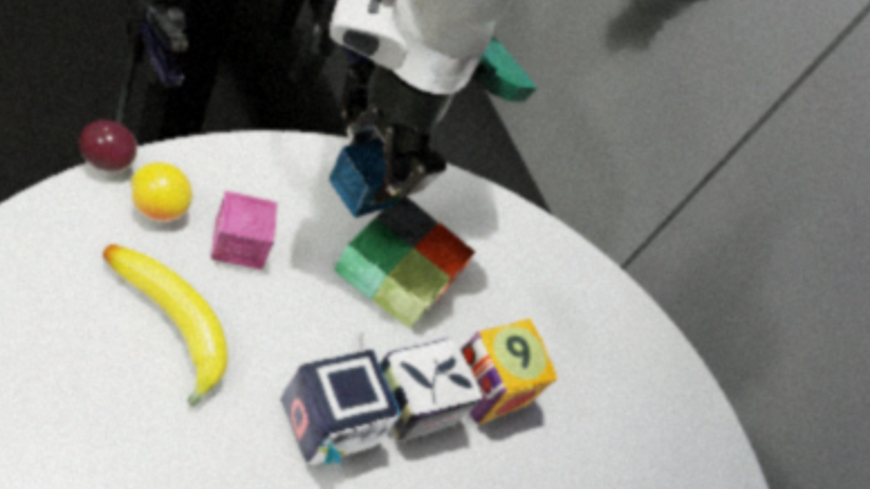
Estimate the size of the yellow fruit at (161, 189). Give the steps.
Actual size ≈ 6.1 cm
Endpoints: (161, 161), (161, 222)
Apparent size = 222 - 161 = 61 px
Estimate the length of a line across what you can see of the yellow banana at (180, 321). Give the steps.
Actual size ≈ 15.3 cm
Endpoints: (140, 253), (217, 384)
Apparent size = sqrt((217 - 140)^2 + (384 - 253)^2) = 152 px
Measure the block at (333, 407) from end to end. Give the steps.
Actual size ≈ 10.6 cm
Endpoints: (289, 425), (389, 385)
Apparent size = sqrt((389 - 289)^2 + (425 - 385)^2) = 108 px
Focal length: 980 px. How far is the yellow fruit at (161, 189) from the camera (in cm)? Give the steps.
Distance from the camera = focal length * actual size / apparent size = 980 * 6.1 / 61 = 98.0 cm
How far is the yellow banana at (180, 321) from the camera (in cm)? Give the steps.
Distance from the camera = focal length * actual size / apparent size = 980 * 15.3 / 152 = 98.6 cm
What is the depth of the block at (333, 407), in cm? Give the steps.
Distance from the camera = focal length * actual size / apparent size = 980 * 10.6 / 108 = 96.2 cm
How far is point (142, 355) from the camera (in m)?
0.943
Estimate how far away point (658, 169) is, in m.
2.037
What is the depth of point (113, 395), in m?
0.911
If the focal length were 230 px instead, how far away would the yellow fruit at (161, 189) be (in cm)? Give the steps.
Distance from the camera = focal length * actual size / apparent size = 230 * 6.1 / 61 = 23.0 cm
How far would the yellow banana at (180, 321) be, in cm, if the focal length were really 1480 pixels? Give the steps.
Distance from the camera = focal length * actual size / apparent size = 1480 * 15.3 / 152 = 149.0 cm
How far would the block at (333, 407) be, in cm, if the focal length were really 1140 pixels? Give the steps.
Distance from the camera = focal length * actual size / apparent size = 1140 * 10.6 / 108 = 111.9 cm
